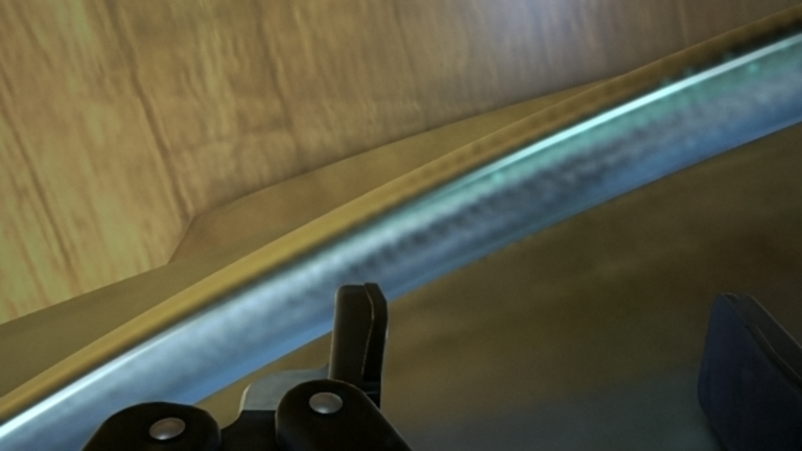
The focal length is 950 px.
what sideways move puts the gripper in line with pixel (590, 165)? I need it in centimetres. Leave out the unit. Positive means right.
+1.5
Which side would I find pixel (445, 163) on relative to my fingers, left or right?
left
Along the gripper's forward direction, how far do the fingertips have left to pixel (137, 308)? I need it in centimetres. Leave out the unit.
16.0
With respect to the gripper, is pixel (137, 308) located on the left or on the right?
left
In the gripper frame, where vertically is pixel (590, 165) compared with the gripper's line of pointing? I need it in centimetres. Leave out the unit. Positive means up.
+2.3
How far back from the lens is pixel (445, 163)? I need it in centimetres. Leave out the unit.
19.7
